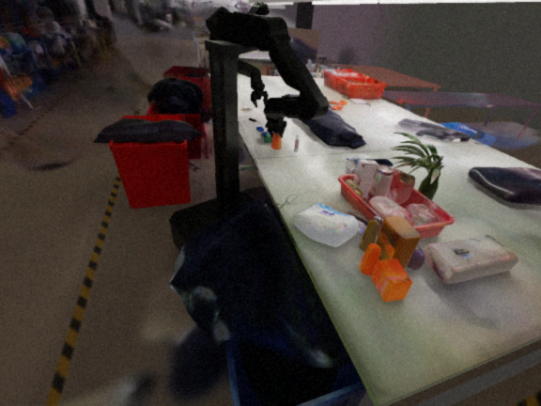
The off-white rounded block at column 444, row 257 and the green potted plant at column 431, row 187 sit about three hundred eighty-six millimetres from each other.
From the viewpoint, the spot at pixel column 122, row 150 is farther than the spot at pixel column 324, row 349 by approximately one thousand one hundred eighty-three millimetres.
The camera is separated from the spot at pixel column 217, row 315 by eight hundred eighty-five millimetres.
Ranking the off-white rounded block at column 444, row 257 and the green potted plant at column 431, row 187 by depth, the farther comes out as the green potted plant.
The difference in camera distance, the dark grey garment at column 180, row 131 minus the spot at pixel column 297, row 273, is one thousand two hundred eighty-seven millimetres.
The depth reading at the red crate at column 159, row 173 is two thousand one hundred seventy-nine millimetres.
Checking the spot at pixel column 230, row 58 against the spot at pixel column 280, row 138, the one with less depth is the spot at pixel column 230, row 58.
